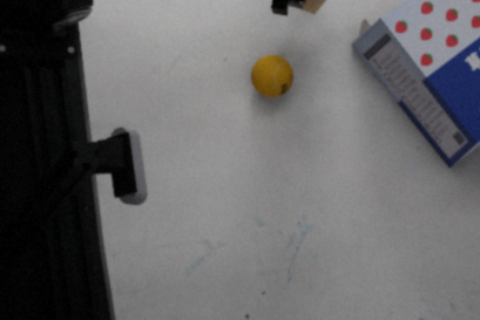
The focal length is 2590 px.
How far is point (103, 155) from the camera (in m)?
2.932
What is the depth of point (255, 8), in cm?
359.5
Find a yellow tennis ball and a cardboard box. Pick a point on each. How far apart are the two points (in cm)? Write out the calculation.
Yellow tennis ball: at (268, 68), depth ≈ 351.1 cm
Cardboard box: at (453, 45), depth ≈ 352.0 cm
Gap across the image ≈ 25.4 cm
Depth gap = 352.0 - 351.1 = 0.9 cm
Total distance = √(gap across the image² + depth gap²) = √(25.4² + 0.9²) = 25.4 cm
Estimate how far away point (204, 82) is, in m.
3.539
